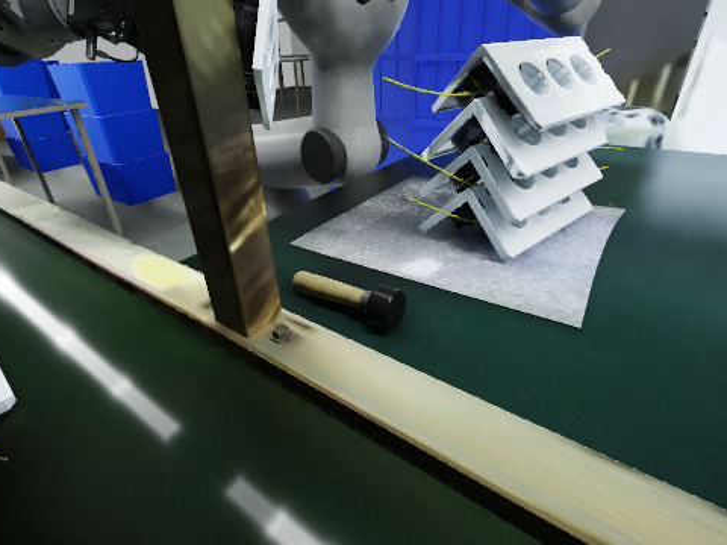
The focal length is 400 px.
Along the camera's viewing axis, the post near column 215, row 87 is two hundred sixteen millimetres out.
Measured in 3D, the distance from the post near column 215, row 87 to the surface at column 190, row 129 is twenty-eight millimetres.
Seen from the camera, the surface at column 691, row 270 lies at a depth of three hundred ninety-four millimetres.
